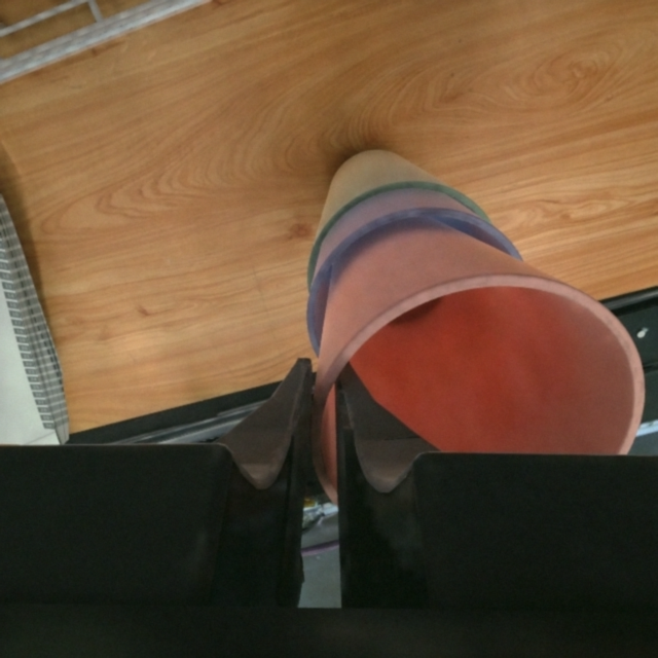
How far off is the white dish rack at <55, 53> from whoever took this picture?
190 millimetres
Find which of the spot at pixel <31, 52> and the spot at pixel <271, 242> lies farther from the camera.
the spot at pixel <271, 242>
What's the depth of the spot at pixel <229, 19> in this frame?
288 millimetres
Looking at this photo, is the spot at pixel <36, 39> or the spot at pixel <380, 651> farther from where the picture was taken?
the spot at pixel <36, 39>
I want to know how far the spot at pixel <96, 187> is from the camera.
330 millimetres
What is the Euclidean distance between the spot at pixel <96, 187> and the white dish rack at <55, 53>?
148 millimetres
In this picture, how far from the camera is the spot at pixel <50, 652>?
29 millimetres
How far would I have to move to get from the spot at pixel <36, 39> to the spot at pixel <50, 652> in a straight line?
352 millimetres
